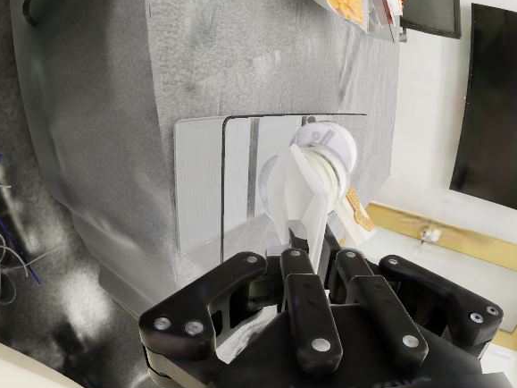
(1) Determine if the end effector, advanced 10 cm along its pointing direction, would still be short of the white spool @ <349, 162>.
A. No B. Yes
Solution: B.
(2) What side-to-side motion aligns the claw with the white spool @ <349, 162>?
A. 7.9 cm to the left B. 7.9 cm to the right
Solution: B.
(3) How far is the spool @ <337, 191> in front of your fingers, counting only the gripper's forward direction?
A. 24.3 cm B. 14.9 cm
Solution: B.
(4) The spool @ <337, 191>, relative to the gripper: left side or right side?
A. right B. left
Solution: A.
